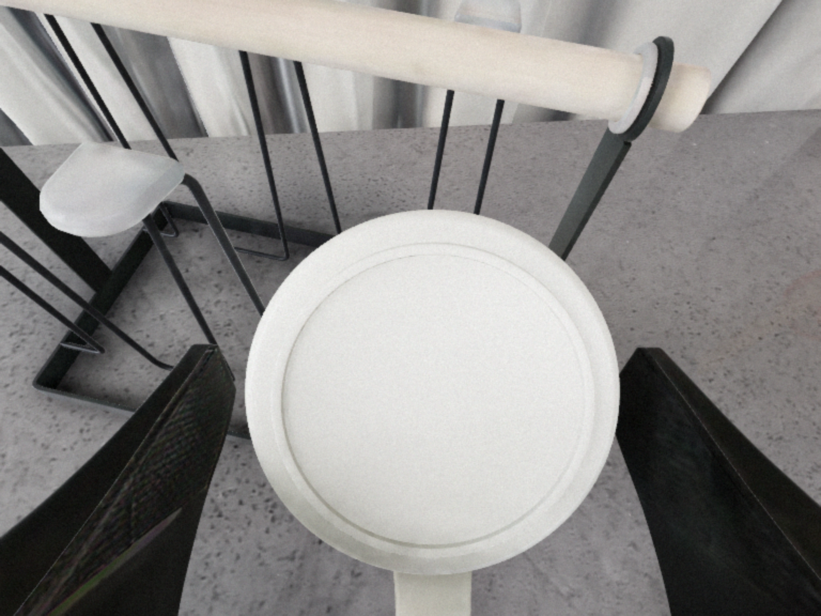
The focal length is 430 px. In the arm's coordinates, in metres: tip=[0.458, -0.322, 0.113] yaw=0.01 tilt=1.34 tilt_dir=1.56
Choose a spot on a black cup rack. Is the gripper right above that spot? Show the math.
Black cup rack: at (632, 82)
Going straight down, the gripper lands at: (408, 439)
Error right in the picture ≈ 0.040 m
Error up in the picture ≈ 0.049 m
Picture right, in the arm's axes = (cos(yaw), sin(yaw)) = (cos(0.01), sin(0.01)) = (1.000, 0.010)
Picture up, in the arm's axes = (-sin(yaw), cos(yaw)) = (-0.010, 1.000)
Move = error right · picture right + error up · picture up = 0.040 · (1.000, 0.010) + 0.049 · (-0.010, 1.000) = (0.040, 0.049) m
New position = tip + move = (0.458, -0.322) + (0.040, 0.049) = (0.498, -0.273) m
Length of the move = √(0.040² + 0.049²) = 0.063 m
Lined up (within 0.02 m)? 0.063 ≥ 0.02, so no
